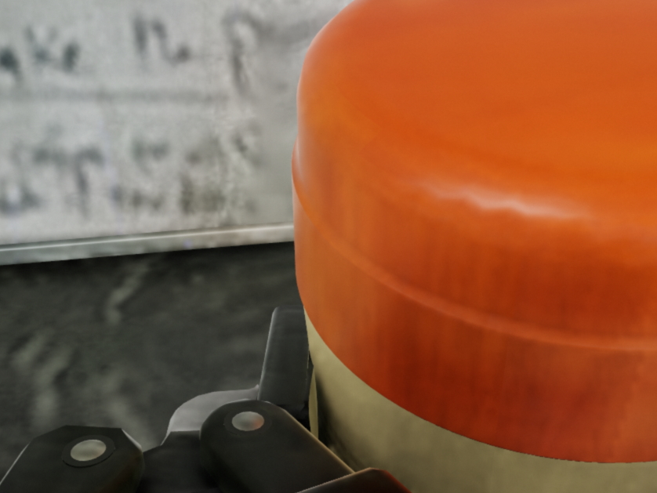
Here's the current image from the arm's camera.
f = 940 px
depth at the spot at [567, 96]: 0.104 m
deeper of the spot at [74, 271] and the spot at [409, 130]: the spot at [74, 271]
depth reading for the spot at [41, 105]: 0.371 m
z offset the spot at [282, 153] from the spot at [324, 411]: 0.245 m
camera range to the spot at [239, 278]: 0.390 m
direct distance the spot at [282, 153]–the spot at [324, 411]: 0.253 m
